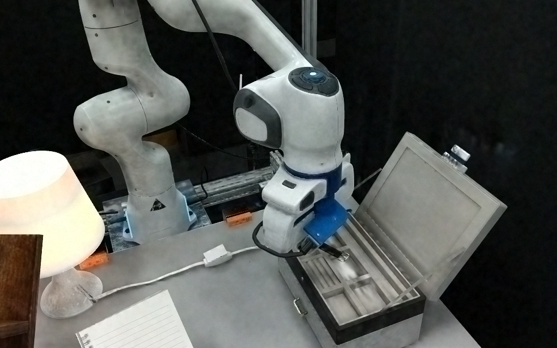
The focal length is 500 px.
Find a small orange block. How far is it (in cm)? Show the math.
Location: (244, 217)
Endpoints: (227, 222), (251, 215)
Apparent size = √((251 − 227)² + (222 − 215)²) = 25 px
Real size ≈ 5.8 cm
Distance = focal length × real size / apparent size = 500 × 5.8 / 25 = 116.0 cm
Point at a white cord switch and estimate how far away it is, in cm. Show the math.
Location: (218, 253)
Endpoints: (204, 262), (227, 251)
Apparent size = √((227 − 204)² + (262 − 251)²) = 25 px
Real size ≈ 5.1 cm
Distance = focal length × real size / apparent size = 500 × 5.1 / 25 = 102.0 cm
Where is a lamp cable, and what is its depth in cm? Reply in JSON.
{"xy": [98, 297], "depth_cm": 95.0}
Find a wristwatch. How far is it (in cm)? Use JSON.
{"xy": [330, 251], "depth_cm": 81.1}
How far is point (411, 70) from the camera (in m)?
1.253
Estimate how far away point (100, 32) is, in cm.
93.1
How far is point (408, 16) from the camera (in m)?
1.201
